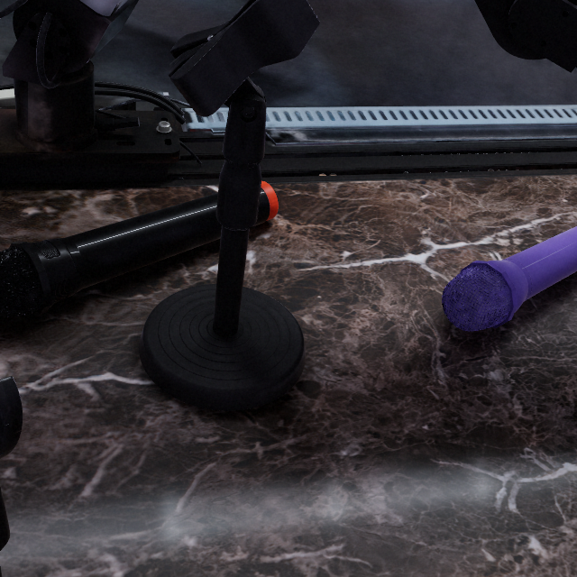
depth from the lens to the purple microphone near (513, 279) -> ~0.625 metres.
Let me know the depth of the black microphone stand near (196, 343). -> ~0.571 metres.
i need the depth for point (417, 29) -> ~1.058 metres.
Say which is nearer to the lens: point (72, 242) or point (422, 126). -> Point (72, 242).
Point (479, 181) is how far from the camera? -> ~0.809 metres.
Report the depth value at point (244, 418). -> ~0.552 metres.
